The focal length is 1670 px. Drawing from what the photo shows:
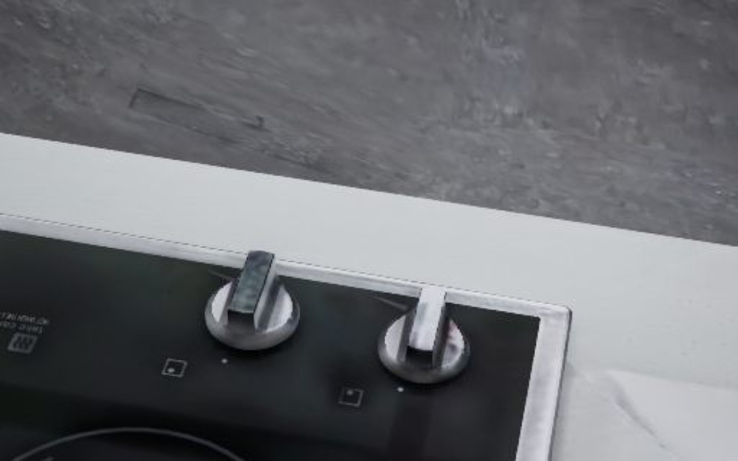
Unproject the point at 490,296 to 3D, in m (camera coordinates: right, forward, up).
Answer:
(0.057, 0.777, -0.031)

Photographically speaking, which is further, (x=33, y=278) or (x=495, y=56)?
(x=495, y=56)

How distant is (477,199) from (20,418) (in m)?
1.491

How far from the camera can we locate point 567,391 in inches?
29.09

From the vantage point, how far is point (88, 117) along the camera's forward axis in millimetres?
2265

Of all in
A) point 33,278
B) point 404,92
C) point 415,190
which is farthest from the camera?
point 404,92

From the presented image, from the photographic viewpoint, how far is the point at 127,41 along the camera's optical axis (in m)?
2.398

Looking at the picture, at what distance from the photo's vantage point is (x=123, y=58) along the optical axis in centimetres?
236.7

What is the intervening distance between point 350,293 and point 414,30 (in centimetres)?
170.0

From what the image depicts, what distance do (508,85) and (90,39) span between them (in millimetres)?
603

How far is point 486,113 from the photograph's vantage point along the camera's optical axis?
7.560ft

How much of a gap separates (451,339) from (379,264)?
2.82 inches

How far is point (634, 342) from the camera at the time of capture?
2.518ft

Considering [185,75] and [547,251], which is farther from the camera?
[185,75]

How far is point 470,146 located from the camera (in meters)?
2.250

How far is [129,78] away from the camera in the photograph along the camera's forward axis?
2.333 metres

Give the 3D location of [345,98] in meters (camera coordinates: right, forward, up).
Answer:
(-0.033, 2.317, 0.183)

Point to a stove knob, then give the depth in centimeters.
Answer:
(252, 297), 73.4 centimeters
